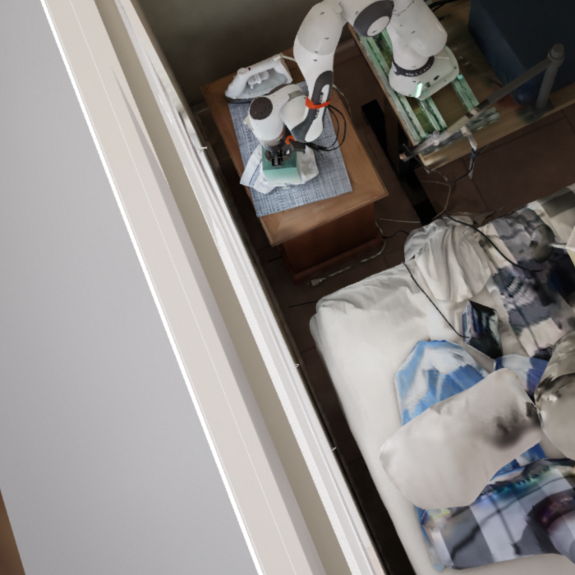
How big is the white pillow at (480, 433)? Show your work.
Physical span ≈ 43.9 cm
Opposite edges: (400, 491), (530, 398)
Apparent span = √((530 - 400)² + (491 - 398)²) = 160 px
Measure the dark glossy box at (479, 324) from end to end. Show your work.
Physical span ≈ 16.1 cm
Opposite edges: (476, 302), (484, 354)
Apparent span = √((484 - 476)² + (354 - 302)²) = 53 px
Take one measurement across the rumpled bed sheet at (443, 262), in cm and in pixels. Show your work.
Physical span ≈ 20.1 cm
Opposite edges: (422, 272), (480, 246)
Apparent span = √((480 - 422)² + (272 - 246)²) = 64 px
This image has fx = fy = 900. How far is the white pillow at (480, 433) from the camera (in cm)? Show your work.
Distance = focal length × physical span / apparent span = 900 × 43.9 / 160 = 246.9 cm
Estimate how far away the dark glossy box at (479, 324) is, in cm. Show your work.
Distance = focal length × physical span / apparent span = 900 × 16.1 / 53 = 273.4 cm
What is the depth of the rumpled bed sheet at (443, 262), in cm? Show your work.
Distance = focal length × physical span / apparent span = 900 × 20.1 / 64 = 282.7 cm
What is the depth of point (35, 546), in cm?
132.9
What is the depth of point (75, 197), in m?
1.492
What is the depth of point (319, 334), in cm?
285.9
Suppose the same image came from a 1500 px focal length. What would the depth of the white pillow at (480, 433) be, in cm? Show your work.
Distance = focal length × physical span / apparent span = 1500 × 43.9 / 160 = 411.6 cm
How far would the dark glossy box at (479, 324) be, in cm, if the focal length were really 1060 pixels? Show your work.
Distance = focal length × physical span / apparent span = 1060 × 16.1 / 53 = 322.0 cm
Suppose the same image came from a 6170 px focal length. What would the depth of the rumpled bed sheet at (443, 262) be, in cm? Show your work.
Distance = focal length × physical span / apparent span = 6170 × 20.1 / 64 = 1937.8 cm
